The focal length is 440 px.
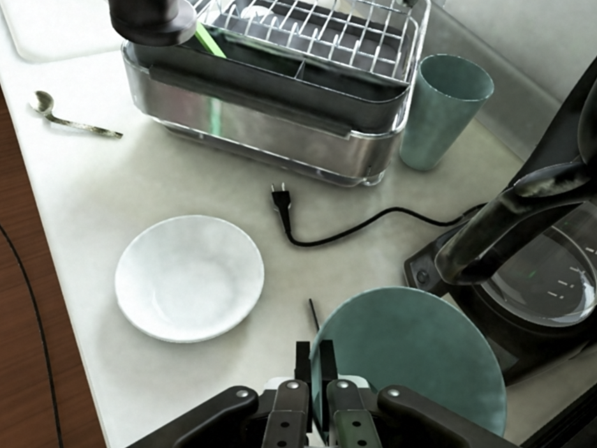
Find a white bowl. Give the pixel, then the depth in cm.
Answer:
(168, 283), 44.5 cm

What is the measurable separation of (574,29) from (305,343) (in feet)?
1.854

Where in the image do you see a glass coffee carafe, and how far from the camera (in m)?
(567, 253), 0.370 m

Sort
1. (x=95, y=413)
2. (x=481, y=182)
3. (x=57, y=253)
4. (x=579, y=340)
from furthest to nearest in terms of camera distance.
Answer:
(x=95, y=413)
(x=481, y=182)
(x=57, y=253)
(x=579, y=340)

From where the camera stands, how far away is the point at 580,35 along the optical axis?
542 mm

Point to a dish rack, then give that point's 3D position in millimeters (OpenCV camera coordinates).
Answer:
[310, 101], at (12, -121, 435)

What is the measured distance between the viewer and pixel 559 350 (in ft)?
1.350

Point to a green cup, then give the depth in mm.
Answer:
(440, 78), 554 mm

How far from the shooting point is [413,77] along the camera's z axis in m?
0.509

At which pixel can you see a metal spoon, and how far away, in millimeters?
(41, 99), 579 millimeters

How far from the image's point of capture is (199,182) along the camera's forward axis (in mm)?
535

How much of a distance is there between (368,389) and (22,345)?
4.590 ft

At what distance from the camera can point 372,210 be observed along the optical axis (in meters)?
0.543

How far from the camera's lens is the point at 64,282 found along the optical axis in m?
0.438

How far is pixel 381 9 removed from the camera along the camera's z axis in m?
0.804

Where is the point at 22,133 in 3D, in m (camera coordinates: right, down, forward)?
(-0.338, -0.111, 0.545)

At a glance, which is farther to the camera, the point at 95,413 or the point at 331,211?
the point at 95,413

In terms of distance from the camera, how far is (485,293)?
1.459 ft

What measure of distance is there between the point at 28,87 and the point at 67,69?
0.198 feet

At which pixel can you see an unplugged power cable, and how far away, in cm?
[282, 200], 51.6 cm

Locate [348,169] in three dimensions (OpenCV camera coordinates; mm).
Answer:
(54, -59, 478)

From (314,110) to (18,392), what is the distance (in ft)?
4.000

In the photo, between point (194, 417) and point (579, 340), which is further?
point (579, 340)
